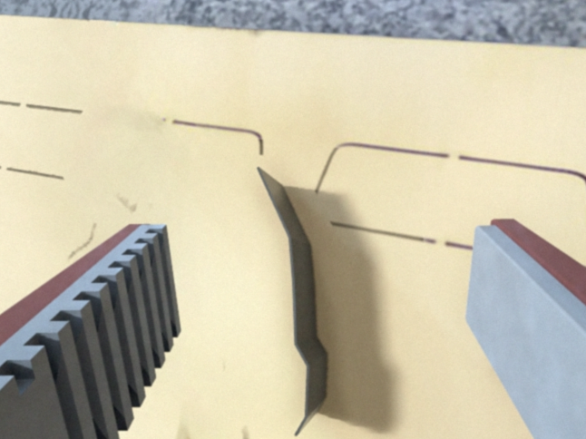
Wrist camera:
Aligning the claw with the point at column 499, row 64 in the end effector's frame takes sixty-one millimetres to the right and thirty-five millimetres up.
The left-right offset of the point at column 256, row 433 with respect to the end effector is twenty-two millimetres to the left.
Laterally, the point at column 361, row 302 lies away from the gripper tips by thirteen millimetres to the right.
